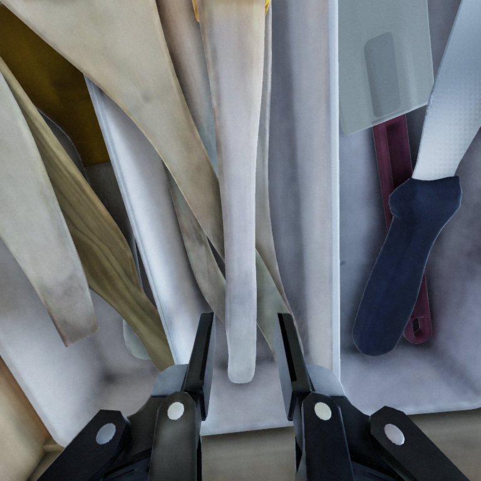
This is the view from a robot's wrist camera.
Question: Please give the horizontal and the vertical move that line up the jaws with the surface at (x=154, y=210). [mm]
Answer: I'd say 48 millimetres left and 52 millimetres up.

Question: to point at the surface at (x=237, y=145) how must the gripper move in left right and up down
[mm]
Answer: About 4 millimetres left and 84 millimetres up.

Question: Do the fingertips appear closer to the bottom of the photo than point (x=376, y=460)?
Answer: No.

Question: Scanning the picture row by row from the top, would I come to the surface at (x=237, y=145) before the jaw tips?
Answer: Yes.

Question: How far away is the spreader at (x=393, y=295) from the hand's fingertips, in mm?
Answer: The fingertips are 94 millimetres from the spreader.

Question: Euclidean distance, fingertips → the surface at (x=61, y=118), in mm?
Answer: Approximately 146 millimetres.

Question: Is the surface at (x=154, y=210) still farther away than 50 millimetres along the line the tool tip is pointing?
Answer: no

